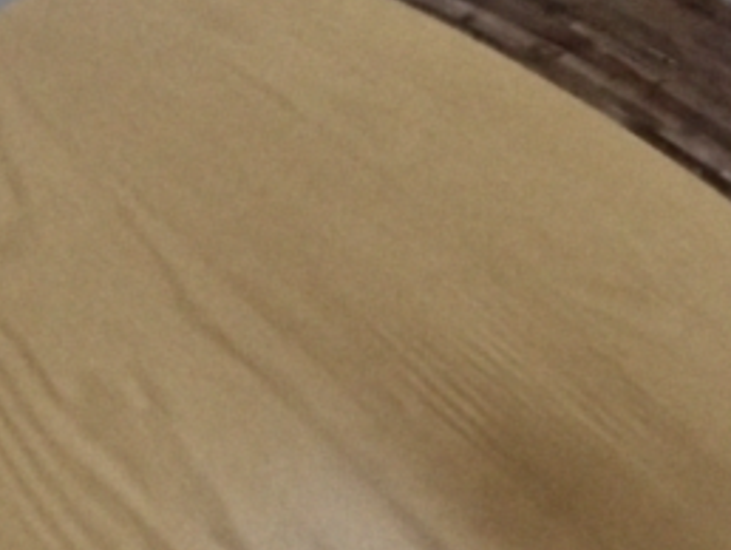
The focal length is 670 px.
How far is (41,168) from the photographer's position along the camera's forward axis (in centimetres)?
31.5

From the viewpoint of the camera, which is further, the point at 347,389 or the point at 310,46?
the point at 310,46

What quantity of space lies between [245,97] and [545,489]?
240 millimetres

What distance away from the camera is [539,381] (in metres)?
0.233

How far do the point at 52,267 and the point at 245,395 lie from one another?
0.115 metres

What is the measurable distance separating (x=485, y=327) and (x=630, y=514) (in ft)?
0.286

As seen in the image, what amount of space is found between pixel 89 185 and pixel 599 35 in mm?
1628

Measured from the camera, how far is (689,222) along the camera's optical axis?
277mm

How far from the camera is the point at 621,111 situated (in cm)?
143.2

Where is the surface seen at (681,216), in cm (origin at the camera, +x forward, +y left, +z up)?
(27.9, -14.2, 3.0)

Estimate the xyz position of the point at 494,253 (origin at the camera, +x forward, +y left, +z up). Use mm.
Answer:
(268, -52, 9)

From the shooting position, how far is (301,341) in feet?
0.809

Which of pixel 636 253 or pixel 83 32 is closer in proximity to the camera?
pixel 636 253

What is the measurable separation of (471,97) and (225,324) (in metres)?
0.170

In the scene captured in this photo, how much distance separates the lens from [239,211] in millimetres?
287

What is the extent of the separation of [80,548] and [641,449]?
0.657 feet

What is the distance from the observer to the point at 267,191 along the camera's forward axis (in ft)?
0.963

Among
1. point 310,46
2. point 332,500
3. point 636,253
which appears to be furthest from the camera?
point 310,46

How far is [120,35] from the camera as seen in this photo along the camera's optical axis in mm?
385

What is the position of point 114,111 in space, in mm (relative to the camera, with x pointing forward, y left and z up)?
(337, 134, 91)

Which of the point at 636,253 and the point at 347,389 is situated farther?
the point at 636,253

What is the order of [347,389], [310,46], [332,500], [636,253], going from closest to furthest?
[332,500], [347,389], [636,253], [310,46]

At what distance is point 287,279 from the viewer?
264 mm
